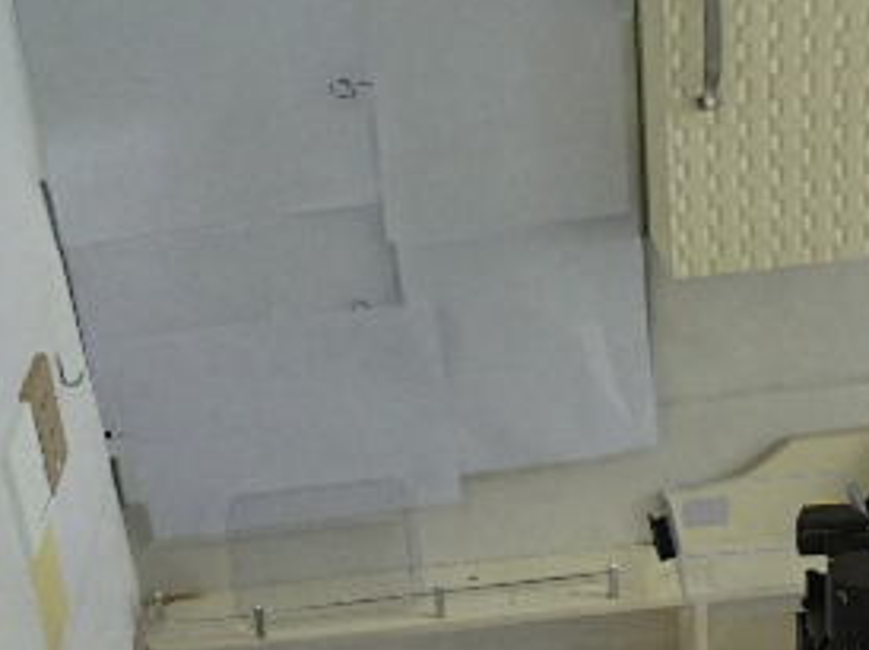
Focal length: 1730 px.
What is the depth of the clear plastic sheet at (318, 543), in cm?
160.3
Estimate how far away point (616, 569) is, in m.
1.570
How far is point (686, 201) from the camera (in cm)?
138.2
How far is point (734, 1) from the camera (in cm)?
130.6
